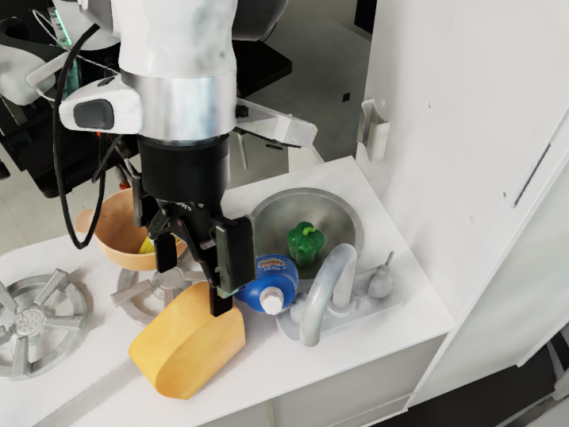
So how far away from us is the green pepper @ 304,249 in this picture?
25.1 inches

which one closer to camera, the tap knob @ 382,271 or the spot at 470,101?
the spot at 470,101

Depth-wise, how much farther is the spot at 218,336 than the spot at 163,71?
6.5 inches

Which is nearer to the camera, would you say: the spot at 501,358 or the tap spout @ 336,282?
the tap spout @ 336,282

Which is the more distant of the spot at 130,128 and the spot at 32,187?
the spot at 32,187

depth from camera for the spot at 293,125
15.6 inches

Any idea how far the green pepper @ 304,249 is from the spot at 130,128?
13.4 inches

